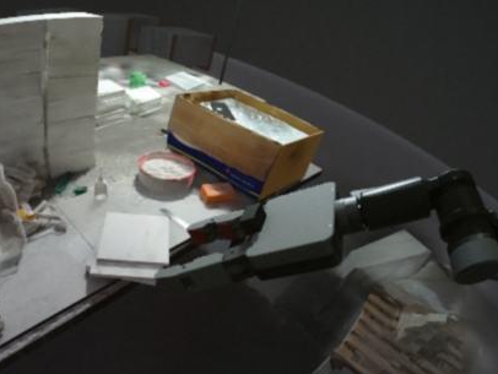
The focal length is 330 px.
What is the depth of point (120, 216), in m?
0.73
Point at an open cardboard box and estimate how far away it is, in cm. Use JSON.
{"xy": [227, 140], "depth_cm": 93.5}
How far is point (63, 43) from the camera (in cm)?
63.3
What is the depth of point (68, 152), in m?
0.85
